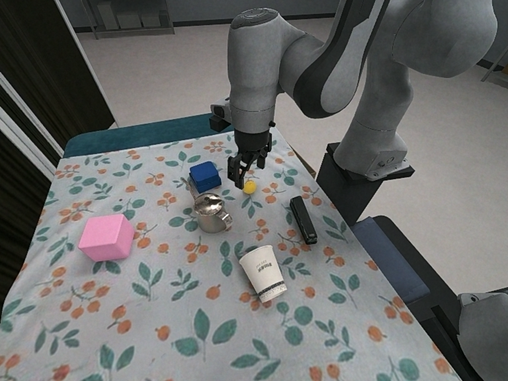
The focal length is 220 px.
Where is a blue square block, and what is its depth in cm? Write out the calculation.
Position in the image: (210, 175)
Opposite edges: (191, 181), (218, 171)
Apparent size = √((218 − 191)² + (181 − 171)²) = 29 px
Actual size ≈ 7.9 cm
Depth = focal length × actual size ÷ apparent size = 220 × 7.9 ÷ 29 = 59.9 cm
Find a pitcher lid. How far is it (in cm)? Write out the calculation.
Position in the image: (208, 201)
Opposite edges: (193, 204), (222, 204)
Apparent size = 222 − 193 = 29 px
Actual size ≈ 6.5 cm
Depth = focal length × actual size ÷ apparent size = 220 × 6.5 ÷ 29 = 49.3 cm
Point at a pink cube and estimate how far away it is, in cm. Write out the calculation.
Position in the image: (112, 245)
Opposite edges: (103, 216), (108, 259)
Apparent size = √((108 − 103)² + (259 − 216)²) = 43 px
Actual size ≈ 9.4 cm
Depth = focal length × actual size ÷ apparent size = 220 × 9.4 ÷ 43 = 48.1 cm
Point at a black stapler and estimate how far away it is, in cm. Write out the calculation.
Position in the image: (298, 205)
Opposite edges: (293, 197), (312, 243)
Apparent size = √((312 − 293)² + (243 − 197)²) = 50 px
Actual size ≈ 12.0 cm
Depth = focal length × actual size ÷ apparent size = 220 × 12.0 ÷ 50 = 52.8 cm
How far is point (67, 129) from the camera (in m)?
1.282
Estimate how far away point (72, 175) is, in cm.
64.9
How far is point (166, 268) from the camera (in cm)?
47.4
